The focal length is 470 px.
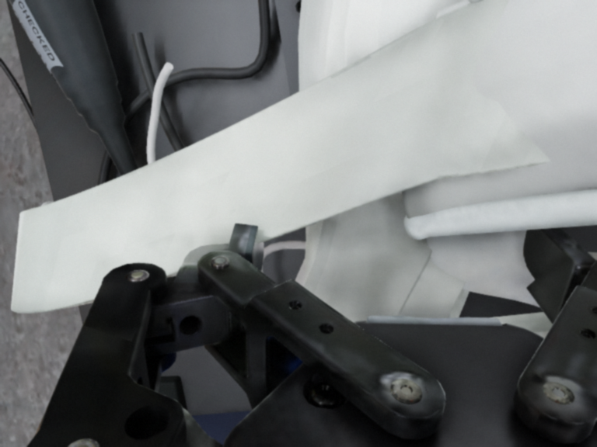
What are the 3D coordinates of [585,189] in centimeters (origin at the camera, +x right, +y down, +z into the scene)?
(7.5, -0.9, 12.3)

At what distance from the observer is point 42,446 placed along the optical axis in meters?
0.071

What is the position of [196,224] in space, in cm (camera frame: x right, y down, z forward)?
(-3.1, 0.0, 14.5)

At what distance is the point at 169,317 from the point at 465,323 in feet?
0.223

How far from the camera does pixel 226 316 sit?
11.8 cm

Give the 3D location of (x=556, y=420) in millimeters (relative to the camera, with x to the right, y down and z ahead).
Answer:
(40, 30, 73)

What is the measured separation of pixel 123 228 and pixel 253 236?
46 millimetres

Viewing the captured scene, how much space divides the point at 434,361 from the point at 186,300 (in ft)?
0.189

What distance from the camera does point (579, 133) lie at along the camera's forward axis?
0.117 metres

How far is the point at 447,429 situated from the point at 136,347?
2.30 inches

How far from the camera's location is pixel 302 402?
82 millimetres

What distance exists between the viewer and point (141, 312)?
0.328 ft

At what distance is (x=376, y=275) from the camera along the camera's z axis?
154 mm

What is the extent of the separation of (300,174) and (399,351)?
0.198 feet

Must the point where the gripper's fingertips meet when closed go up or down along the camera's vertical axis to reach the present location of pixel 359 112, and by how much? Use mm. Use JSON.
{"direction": "up", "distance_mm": 26}

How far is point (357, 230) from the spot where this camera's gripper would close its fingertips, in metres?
0.028

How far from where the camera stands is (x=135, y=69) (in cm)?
26.6

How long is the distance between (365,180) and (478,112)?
3.4 cm

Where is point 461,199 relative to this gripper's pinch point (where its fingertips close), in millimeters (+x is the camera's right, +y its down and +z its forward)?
(16, -3, -40)

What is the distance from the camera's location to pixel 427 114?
0.127m

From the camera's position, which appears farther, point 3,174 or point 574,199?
point 3,174

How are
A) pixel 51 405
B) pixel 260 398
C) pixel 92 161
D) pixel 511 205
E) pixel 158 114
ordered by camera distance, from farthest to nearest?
pixel 92 161 → pixel 158 114 → pixel 511 205 → pixel 260 398 → pixel 51 405

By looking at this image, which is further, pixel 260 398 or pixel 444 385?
pixel 260 398

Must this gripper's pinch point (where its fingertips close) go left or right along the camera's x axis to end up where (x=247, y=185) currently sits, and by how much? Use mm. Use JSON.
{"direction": "left", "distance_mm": 45}

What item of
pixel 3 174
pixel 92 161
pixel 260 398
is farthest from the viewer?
pixel 3 174

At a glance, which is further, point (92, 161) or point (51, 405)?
point (92, 161)

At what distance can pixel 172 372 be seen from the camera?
299 millimetres
